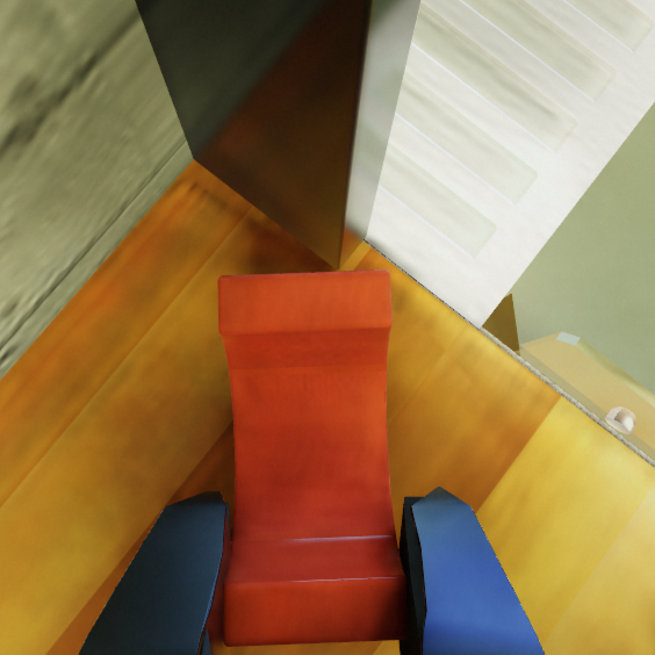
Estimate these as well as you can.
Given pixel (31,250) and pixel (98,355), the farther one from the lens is pixel (98,355).
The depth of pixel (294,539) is 12.1 centimeters.
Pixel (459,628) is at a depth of 9.6 centimeters.
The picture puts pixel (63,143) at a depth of 11.6 centimeters.
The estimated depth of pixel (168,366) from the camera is 16.4 centimeters.
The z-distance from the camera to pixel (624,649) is 16.1 centimeters.
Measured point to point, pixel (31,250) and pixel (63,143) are 2.6 centimeters apart.
